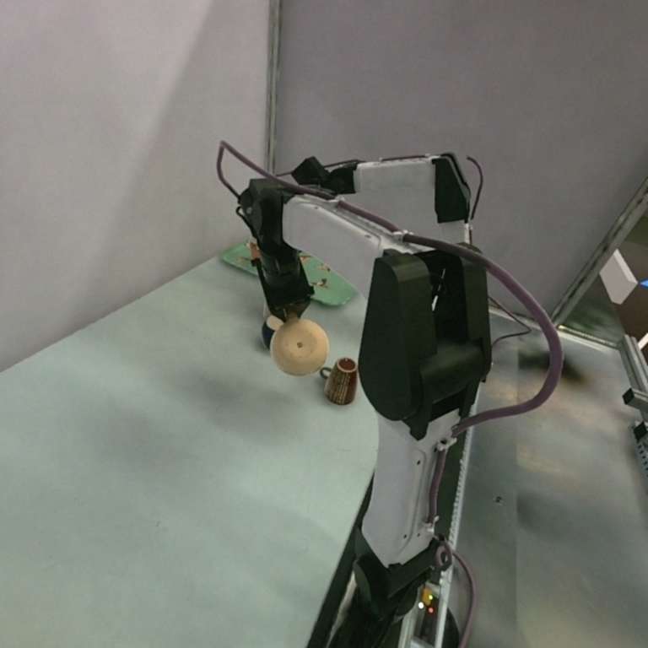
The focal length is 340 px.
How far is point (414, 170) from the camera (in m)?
0.711
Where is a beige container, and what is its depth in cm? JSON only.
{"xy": [298, 338], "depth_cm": 57.5}
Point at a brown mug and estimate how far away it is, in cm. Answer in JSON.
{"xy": [348, 386], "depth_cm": 68.4}
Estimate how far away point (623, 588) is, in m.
0.518
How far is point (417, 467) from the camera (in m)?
0.299
